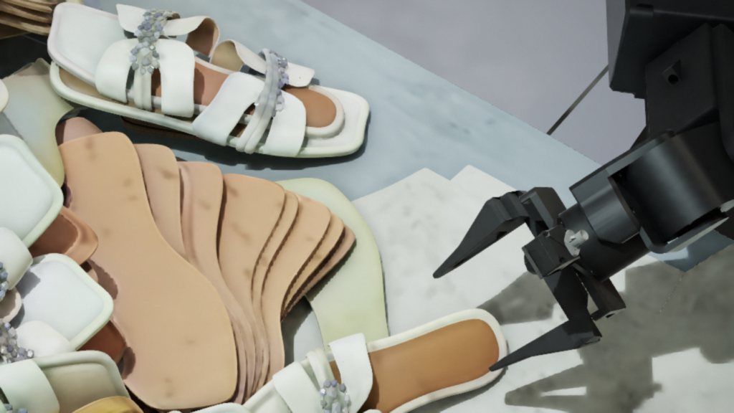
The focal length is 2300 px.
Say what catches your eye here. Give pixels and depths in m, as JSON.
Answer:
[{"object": "sandal", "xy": [105, 62], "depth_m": 1.748}]

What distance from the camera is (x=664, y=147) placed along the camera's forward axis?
5.188 ft

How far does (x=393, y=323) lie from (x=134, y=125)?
0.264 metres

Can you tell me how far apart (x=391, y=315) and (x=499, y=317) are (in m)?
0.081

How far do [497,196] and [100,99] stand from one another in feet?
1.033

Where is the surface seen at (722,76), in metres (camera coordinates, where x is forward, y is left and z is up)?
(1.674, -0.258, 0.095)

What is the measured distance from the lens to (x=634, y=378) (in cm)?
169.6

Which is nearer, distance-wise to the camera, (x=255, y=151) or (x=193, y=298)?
(x=193, y=298)

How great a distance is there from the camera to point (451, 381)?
1664 mm

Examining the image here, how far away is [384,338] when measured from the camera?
1695 mm

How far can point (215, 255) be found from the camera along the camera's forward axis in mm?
1665

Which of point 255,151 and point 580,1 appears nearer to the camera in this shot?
point 255,151

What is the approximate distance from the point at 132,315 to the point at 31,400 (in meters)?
0.178

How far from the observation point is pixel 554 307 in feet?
5.669

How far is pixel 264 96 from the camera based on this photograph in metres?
1.773

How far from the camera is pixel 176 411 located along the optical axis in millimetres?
1536

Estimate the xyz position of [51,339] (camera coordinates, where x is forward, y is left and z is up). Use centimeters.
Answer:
(149.0, 20.4, -8.6)

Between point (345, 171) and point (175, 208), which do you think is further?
point (345, 171)
